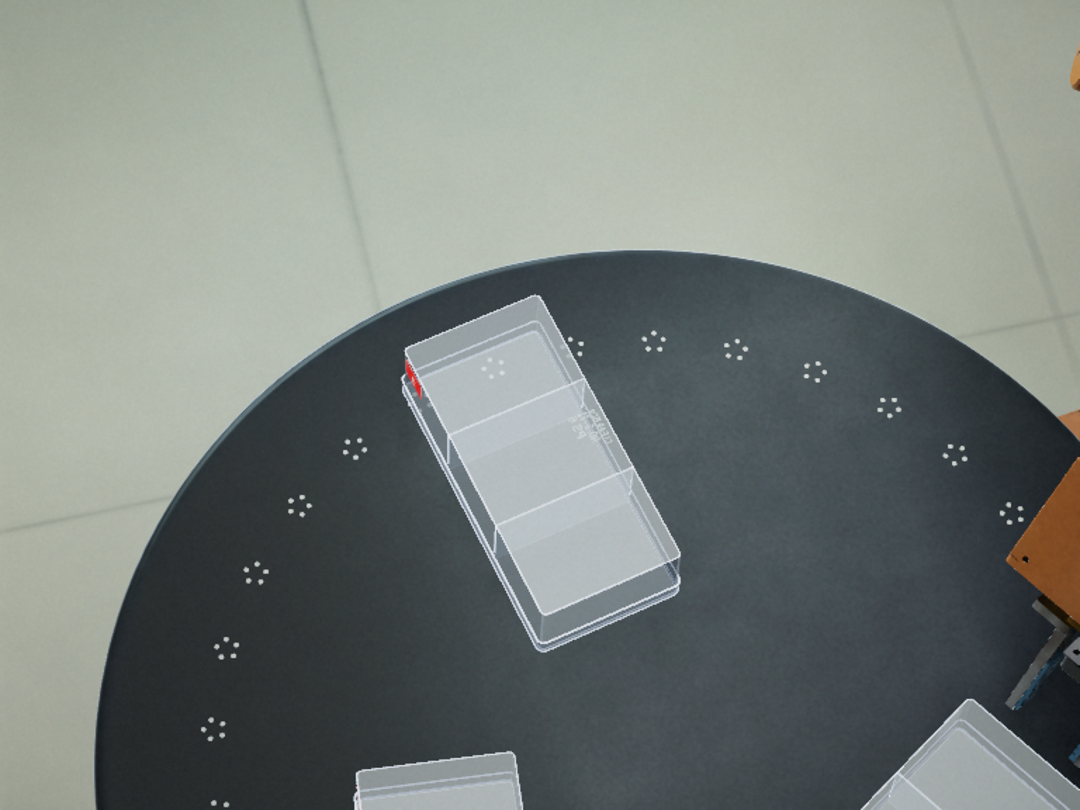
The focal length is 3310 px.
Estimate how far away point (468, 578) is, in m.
2.103
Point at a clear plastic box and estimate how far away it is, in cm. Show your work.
Position in the image: (618, 551)
Edges: (467, 322), (617, 611)
Size in the image = sqrt((617 - 467)^2 + (611 - 322)^2) = 326 px
True size: about 21.2 cm
Depth = focal length * true size / size in the image = 3310 * 21.2 / 326 = 215.3 cm
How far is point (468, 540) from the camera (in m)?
2.115
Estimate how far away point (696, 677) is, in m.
2.076
